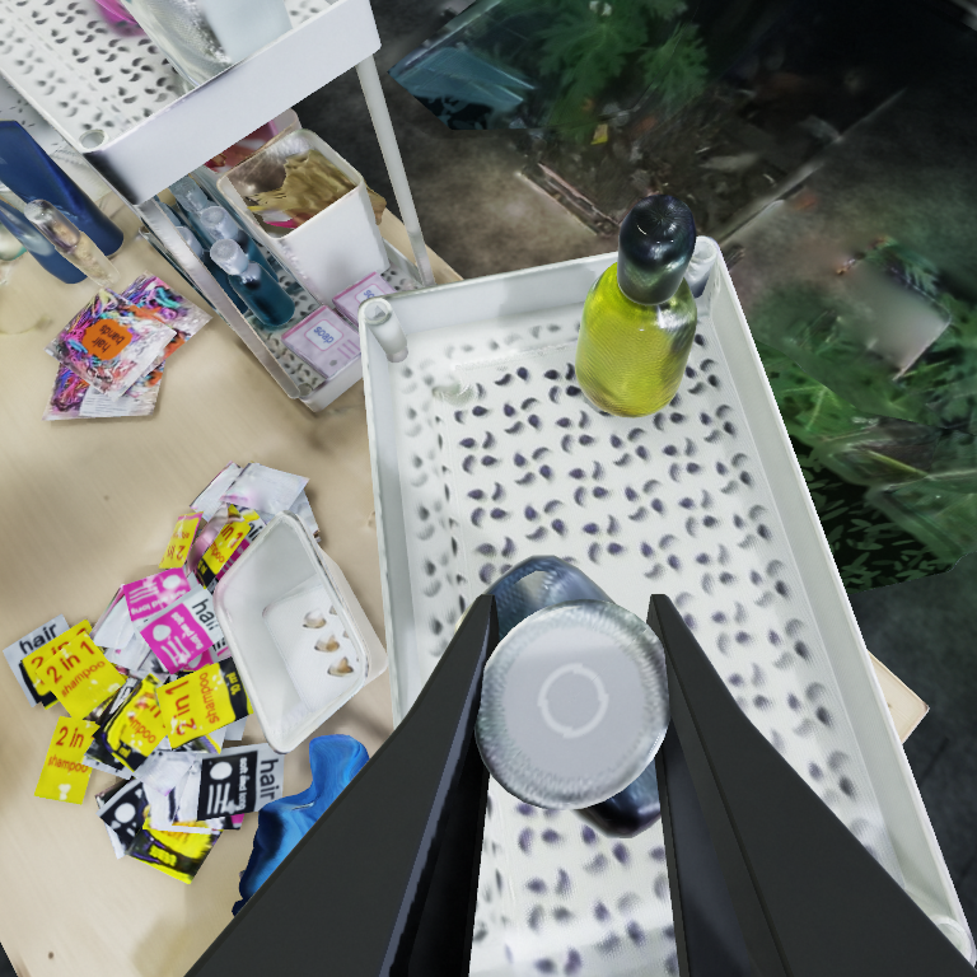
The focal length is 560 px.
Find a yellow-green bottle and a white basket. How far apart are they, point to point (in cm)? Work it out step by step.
Yellow-green bottle: pixel (639, 374), depth ≈ 22.3 cm
White basket: pixel (302, 205), depth ≈ 50.0 cm
Difference in the image plane ≈ 33.4 cm
Depth difference = 50.0 − 22.3 = 27.7 cm
Straight-line distance = √(difference in the image plane² + depth difference²) = √(33.4² + 27.7²) = 43.4 cm
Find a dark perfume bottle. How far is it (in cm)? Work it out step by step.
Location: (607, 709)
Edge pixels: (482, 690), (668, 701)
Span in pixels = √((668 − 482)² + (701 − 690)²) = 186 px
Real span ≈ 3.1 cm
Distance = focal length × real span ÷ span in pixels = 560 × 3.1 ÷ 186 = 9.3 cm
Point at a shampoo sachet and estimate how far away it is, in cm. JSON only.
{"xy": [191, 851], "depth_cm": 41.5}
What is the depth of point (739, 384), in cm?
26.0
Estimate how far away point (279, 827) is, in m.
0.365
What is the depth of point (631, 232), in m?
0.176
